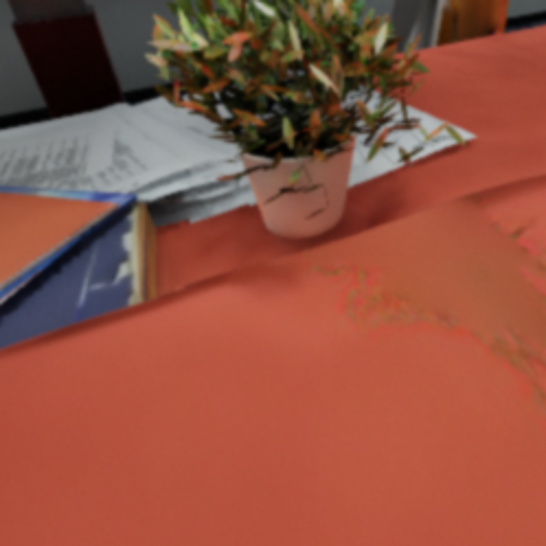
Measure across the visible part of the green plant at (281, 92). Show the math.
True size ≈ 17.6 cm
Edge pixels: (217, 137), (390, 18)
Size in the image = √((390 - 217)² + (137 - 18)²) = 210 px
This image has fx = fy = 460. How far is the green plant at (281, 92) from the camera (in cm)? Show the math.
Depth = focal length · true size / size in the image = 460 · 17.6 / 210 = 38.6 cm
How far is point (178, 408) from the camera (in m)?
0.245
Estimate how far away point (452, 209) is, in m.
0.358
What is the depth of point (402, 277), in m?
0.303
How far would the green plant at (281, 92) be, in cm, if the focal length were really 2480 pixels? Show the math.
Depth = focal length · true size / size in the image = 2480 · 17.6 / 210 = 207.8 cm
